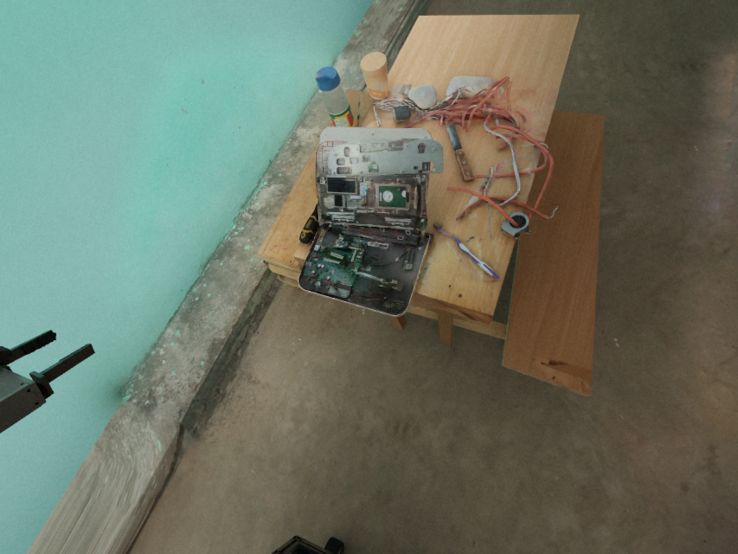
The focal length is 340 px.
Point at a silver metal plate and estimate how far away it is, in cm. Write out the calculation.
Pixel: (402, 158)
Edges: (327, 160), (442, 155)
Size in the image = sqrt((442 - 327)**2 + (160 - 155)**2) = 115 px
Actual size ~ 25.2 cm
Distance from the camera = focal length * actual size / size in the image = 340 * 25.2 / 115 = 74.5 cm
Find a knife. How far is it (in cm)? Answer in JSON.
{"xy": [468, 174], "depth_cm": 81.0}
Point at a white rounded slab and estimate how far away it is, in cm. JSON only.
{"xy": [474, 82], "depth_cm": 90.9}
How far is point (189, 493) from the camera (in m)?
1.417
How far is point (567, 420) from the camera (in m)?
1.205
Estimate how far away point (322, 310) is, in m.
1.586
